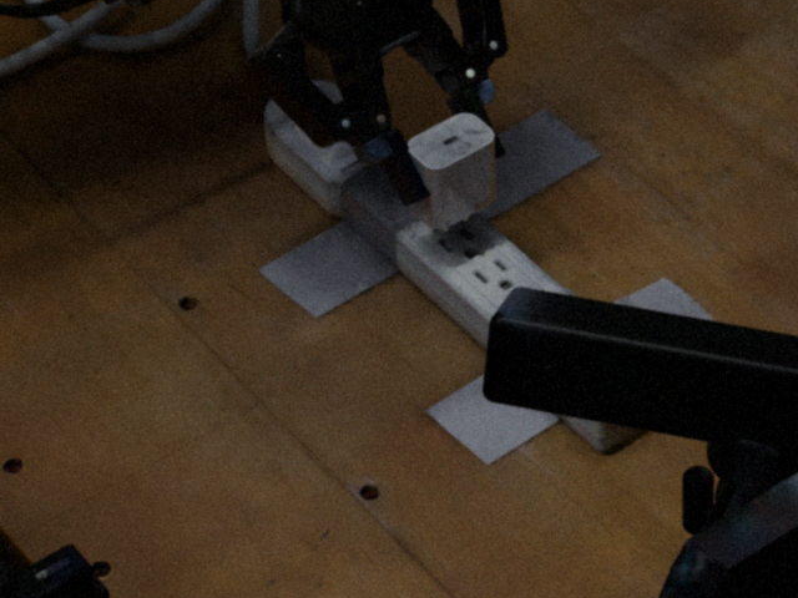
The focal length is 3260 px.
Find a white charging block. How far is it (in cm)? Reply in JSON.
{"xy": [445, 161], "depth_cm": 158.3}
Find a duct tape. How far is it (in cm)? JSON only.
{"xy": [322, 263], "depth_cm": 166.7}
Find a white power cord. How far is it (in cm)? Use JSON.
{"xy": [183, 25], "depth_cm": 177.5}
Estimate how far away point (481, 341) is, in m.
1.62
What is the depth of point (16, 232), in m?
1.68
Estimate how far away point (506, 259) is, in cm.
163.4
